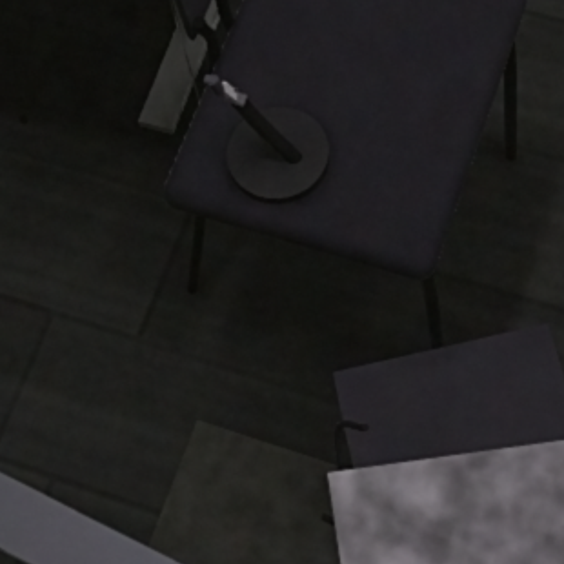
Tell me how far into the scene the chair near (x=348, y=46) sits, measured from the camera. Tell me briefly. Its depth is about 7.3 ft.
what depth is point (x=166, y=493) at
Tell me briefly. It's roughly 8.2 ft from the lens.
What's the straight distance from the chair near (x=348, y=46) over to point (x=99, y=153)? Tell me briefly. Approximately 2.1 ft.
